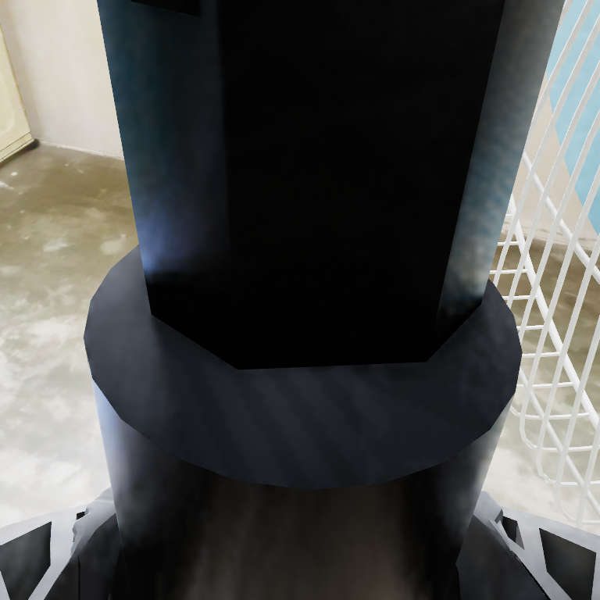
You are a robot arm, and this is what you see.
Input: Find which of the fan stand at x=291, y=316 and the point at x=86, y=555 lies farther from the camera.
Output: My answer is the point at x=86, y=555.
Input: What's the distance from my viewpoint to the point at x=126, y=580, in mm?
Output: Roughly 86 millimeters from the viewpoint.
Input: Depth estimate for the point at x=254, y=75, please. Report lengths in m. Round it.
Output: Around 0.04 meters.
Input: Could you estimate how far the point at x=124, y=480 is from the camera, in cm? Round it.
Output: I'd estimate 6 centimeters.
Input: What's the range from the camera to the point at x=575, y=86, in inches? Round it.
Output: That's 8 inches.
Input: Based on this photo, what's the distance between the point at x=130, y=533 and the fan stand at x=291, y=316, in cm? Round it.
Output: Around 3 centimeters, point to point.
